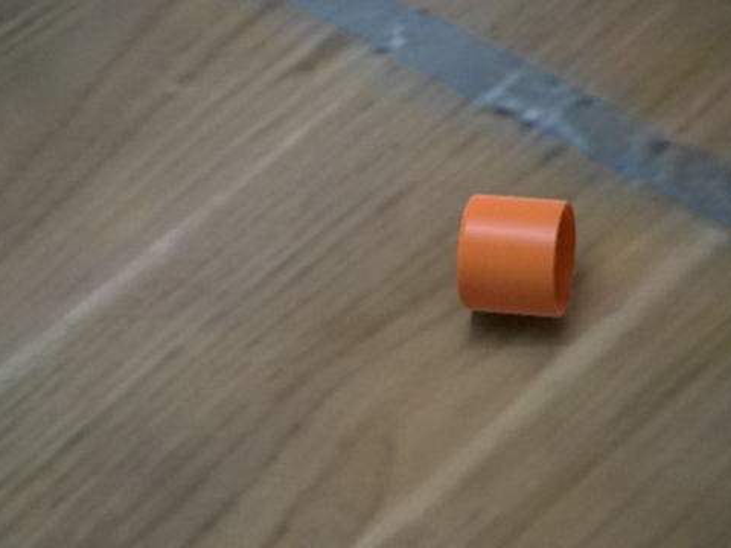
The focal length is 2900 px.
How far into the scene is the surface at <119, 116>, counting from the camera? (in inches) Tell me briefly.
29.9 inches, roughly.

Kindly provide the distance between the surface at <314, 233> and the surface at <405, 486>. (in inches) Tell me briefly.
About 3.5 inches.

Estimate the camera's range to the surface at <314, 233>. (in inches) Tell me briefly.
About 28.2 inches.

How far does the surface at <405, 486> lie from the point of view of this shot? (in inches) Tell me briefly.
About 25.7 inches.

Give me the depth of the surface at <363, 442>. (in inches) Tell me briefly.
I'd say 26.2 inches.

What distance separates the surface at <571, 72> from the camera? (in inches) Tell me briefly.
Estimated at 29.5 inches.

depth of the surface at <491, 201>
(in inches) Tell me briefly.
Depth: 26.7 inches.

